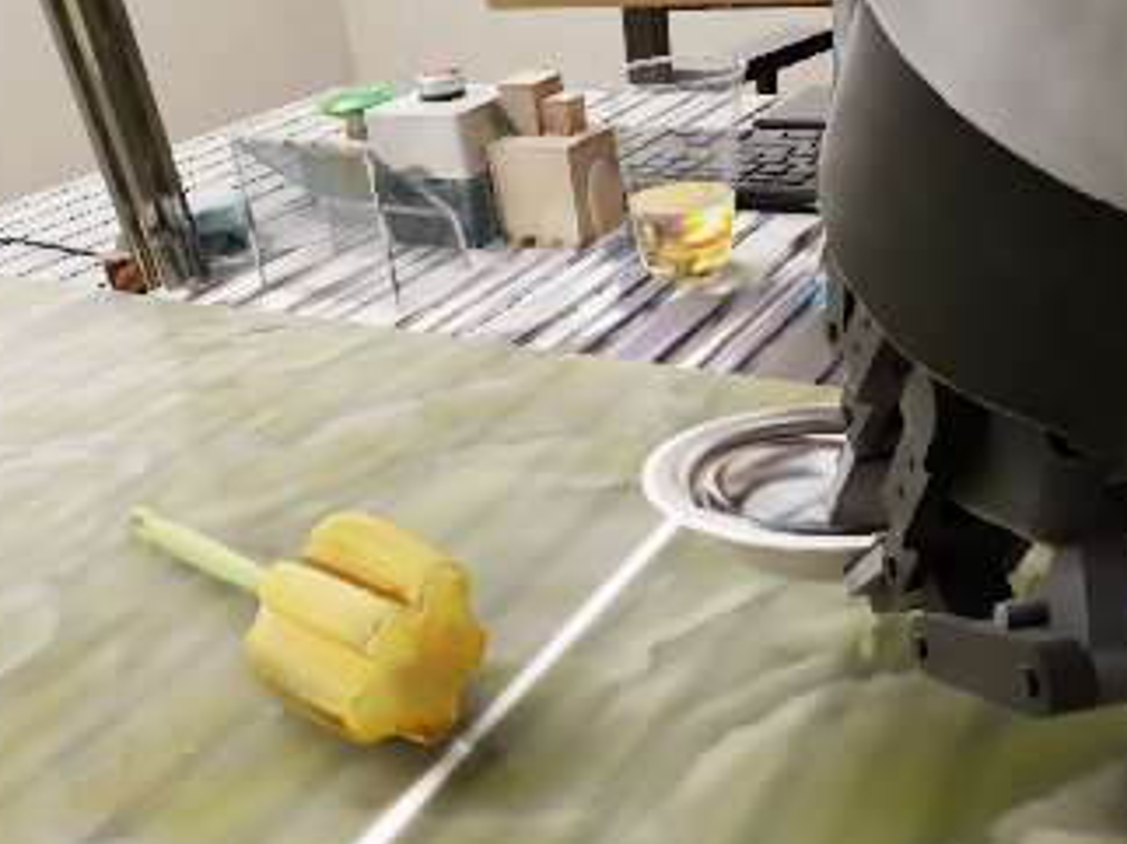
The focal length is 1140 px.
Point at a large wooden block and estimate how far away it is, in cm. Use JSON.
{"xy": [533, 197], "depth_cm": 66.6}
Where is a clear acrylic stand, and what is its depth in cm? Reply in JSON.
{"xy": [372, 239], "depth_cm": 59.8}
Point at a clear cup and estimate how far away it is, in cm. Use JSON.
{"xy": [663, 169], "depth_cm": 57.1}
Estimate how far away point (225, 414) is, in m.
0.529
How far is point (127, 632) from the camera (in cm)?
38.8
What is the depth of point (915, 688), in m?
0.324
